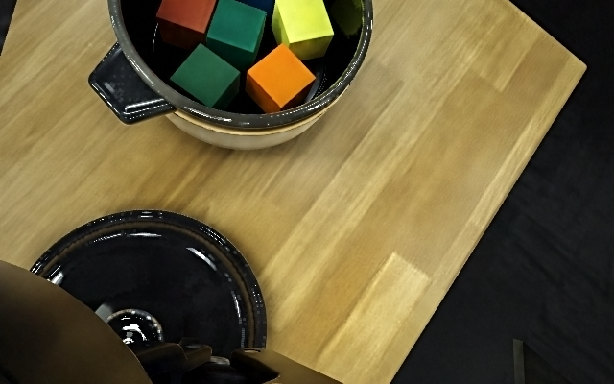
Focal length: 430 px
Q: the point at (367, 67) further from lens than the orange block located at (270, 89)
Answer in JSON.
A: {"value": true}
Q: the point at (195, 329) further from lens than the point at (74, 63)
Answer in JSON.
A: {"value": false}
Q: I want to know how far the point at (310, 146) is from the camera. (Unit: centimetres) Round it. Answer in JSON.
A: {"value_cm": 26}
